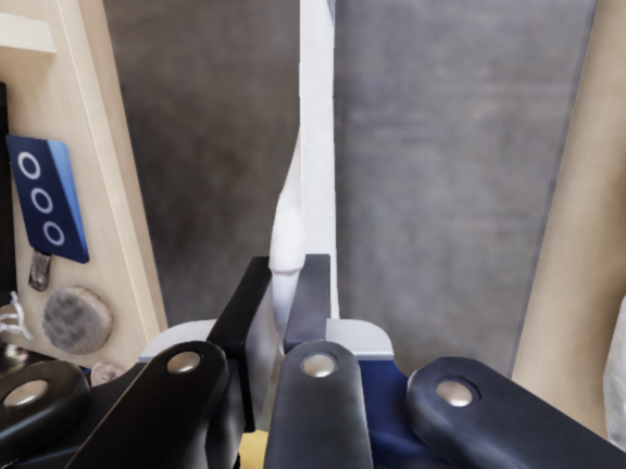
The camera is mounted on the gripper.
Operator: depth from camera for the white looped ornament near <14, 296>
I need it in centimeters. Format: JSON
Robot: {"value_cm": 33.4}
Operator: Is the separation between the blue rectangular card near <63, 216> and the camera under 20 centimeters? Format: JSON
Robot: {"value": false}
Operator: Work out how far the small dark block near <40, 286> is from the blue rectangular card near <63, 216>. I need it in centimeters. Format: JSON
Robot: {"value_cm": 7.9}
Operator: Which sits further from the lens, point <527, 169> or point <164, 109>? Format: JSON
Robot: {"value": "point <164, 109>"}
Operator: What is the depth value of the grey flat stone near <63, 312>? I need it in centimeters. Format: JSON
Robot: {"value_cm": 30.8}
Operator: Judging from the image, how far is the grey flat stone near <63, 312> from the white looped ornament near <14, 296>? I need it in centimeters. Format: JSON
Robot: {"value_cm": 6.5}
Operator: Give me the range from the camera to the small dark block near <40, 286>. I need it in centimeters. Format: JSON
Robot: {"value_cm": 31.3}
